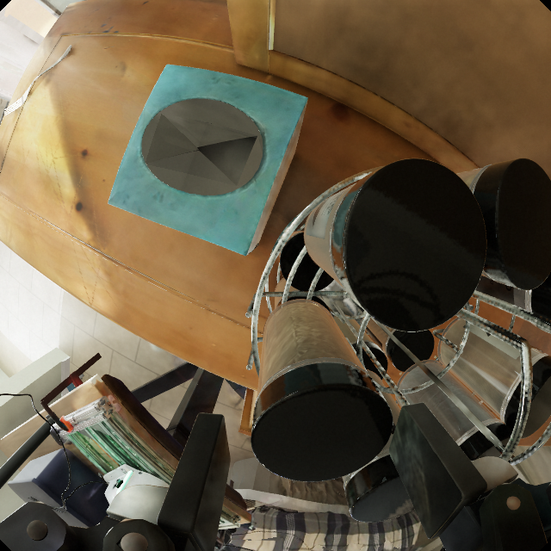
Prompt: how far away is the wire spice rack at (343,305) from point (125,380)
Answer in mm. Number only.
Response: 1531

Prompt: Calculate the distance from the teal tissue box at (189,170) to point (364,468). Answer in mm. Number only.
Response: 186

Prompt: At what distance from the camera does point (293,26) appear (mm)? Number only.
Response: 161

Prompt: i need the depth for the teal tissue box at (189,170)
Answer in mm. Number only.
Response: 152

